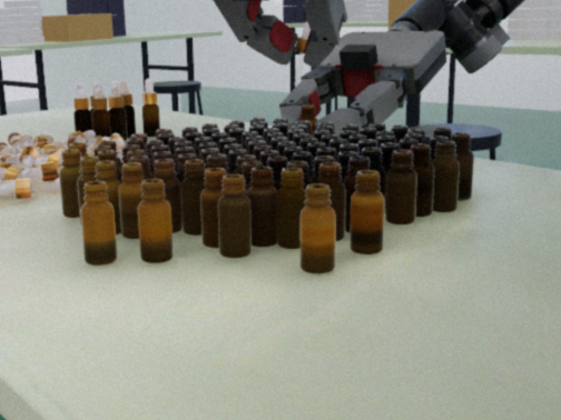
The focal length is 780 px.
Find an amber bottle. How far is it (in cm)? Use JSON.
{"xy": [230, 218], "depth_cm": 55.2}
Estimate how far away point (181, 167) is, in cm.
63.6
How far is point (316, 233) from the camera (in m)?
0.513
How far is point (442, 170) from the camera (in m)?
0.646
